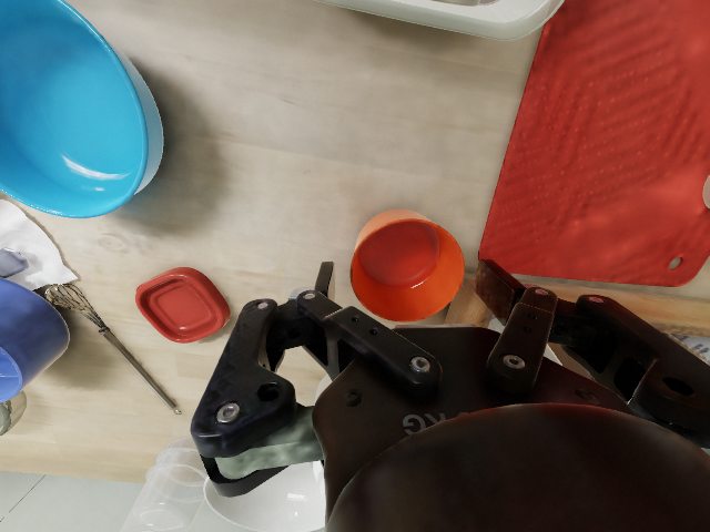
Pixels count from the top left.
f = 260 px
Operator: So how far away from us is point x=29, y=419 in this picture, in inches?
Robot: 11.9 in
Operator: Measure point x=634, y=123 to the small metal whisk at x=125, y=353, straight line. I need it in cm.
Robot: 45.5 cm
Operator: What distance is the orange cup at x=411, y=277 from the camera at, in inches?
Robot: 8.4 in
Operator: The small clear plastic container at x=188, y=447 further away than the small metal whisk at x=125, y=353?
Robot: yes
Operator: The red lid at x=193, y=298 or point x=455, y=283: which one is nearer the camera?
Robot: point x=455, y=283
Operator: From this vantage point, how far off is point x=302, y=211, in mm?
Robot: 205 mm
